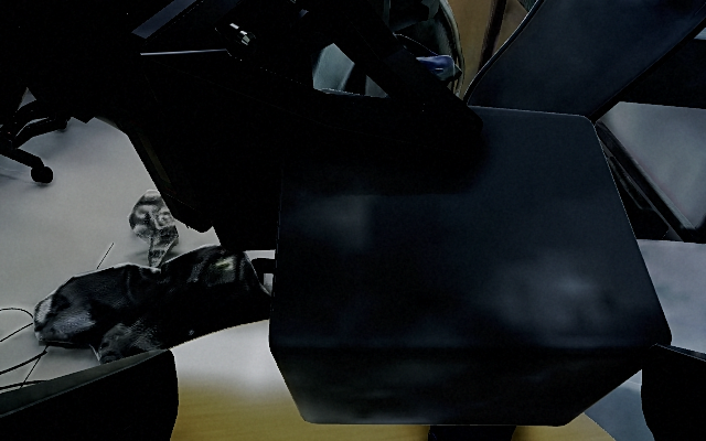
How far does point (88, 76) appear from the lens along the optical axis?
155 millimetres

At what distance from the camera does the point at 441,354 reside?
0.098 metres

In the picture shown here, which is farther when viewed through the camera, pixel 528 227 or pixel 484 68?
pixel 484 68

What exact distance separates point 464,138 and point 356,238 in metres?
0.038

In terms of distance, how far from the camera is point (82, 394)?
65mm

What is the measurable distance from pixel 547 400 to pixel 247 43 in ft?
0.371

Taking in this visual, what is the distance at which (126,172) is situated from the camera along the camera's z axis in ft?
6.056

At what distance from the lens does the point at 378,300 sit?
0.103 m

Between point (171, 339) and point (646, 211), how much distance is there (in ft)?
4.155

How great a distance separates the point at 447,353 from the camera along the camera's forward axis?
0.098m

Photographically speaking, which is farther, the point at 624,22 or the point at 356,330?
the point at 624,22

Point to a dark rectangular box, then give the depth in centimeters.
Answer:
(442, 265), 10.8 centimeters

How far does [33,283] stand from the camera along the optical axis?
1.400m

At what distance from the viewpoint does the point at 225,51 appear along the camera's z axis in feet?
0.386

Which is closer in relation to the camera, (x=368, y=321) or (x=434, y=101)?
(x=368, y=321)

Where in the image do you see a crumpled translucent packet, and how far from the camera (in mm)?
(146, 218), 1590 mm

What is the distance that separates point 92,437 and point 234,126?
0.078m

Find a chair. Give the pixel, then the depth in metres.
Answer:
(40,176), 1.722 metres

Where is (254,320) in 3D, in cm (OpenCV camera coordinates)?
(-25.6, 25.9, 127.1)

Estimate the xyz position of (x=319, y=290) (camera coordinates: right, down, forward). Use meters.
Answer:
(-0.007, 0.015, 0.104)
